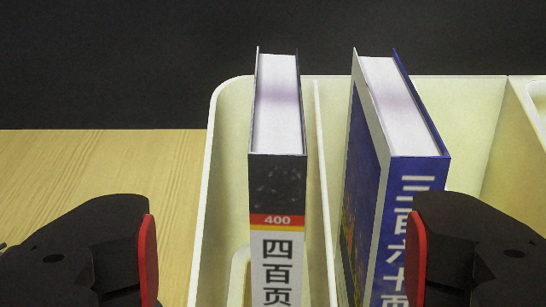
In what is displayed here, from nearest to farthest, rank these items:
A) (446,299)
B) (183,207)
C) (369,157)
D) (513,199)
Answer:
(446,299), (369,157), (513,199), (183,207)

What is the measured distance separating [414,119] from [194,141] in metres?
0.472

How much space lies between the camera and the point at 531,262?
5.73 inches

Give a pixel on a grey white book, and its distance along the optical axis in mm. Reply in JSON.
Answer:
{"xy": [285, 128], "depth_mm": 308}

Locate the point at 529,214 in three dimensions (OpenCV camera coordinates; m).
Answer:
(0.209, 0.050, 0.426)

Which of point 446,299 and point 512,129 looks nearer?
point 446,299

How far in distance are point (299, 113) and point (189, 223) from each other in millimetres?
310

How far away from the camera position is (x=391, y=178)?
0.282 meters

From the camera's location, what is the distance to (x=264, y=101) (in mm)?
334

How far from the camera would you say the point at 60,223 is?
181 millimetres

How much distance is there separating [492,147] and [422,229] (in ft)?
1.171

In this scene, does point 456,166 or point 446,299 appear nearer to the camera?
point 446,299

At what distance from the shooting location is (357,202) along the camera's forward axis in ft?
1.274

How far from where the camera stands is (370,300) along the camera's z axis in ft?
1.092

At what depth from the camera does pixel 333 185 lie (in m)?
0.523

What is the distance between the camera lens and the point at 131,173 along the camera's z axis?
0.680 metres

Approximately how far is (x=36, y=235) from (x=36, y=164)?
579 millimetres

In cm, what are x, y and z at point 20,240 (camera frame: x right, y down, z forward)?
(-27.6, 9.5, 56.9)
